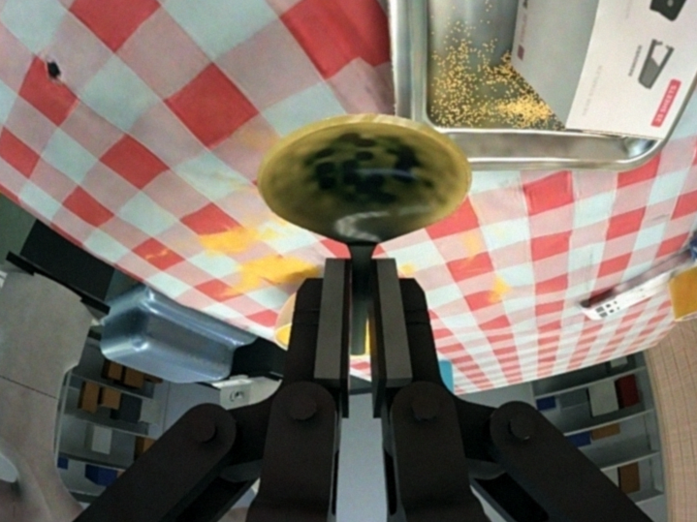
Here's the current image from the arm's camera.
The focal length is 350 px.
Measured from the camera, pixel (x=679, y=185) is 7.6 inches away.
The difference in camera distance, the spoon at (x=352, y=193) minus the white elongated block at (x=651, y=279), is -9.0 inches.
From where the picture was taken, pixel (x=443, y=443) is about 2.1 inches away.
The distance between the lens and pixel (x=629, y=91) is 3.4 inches.
